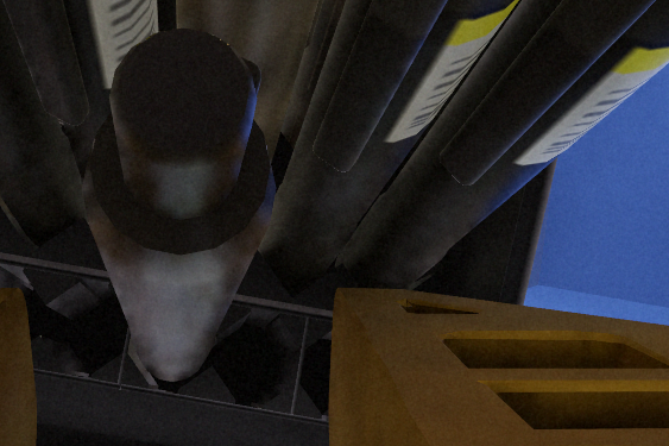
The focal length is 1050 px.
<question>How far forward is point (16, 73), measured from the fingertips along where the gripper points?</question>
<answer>2.2 centimeters</answer>
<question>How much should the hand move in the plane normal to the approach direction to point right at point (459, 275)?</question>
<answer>3.7 centimeters right and 2.7 centimeters down</answer>
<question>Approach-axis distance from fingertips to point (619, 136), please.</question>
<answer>6.8 centimeters</answer>
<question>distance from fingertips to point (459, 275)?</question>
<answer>7.3 centimeters</answer>
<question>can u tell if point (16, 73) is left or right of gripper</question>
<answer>left</answer>
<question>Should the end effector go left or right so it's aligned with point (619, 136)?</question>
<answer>right</answer>
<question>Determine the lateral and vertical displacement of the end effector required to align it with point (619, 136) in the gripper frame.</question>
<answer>6.1 centimeters right and 1.0 centimeters down</answer>
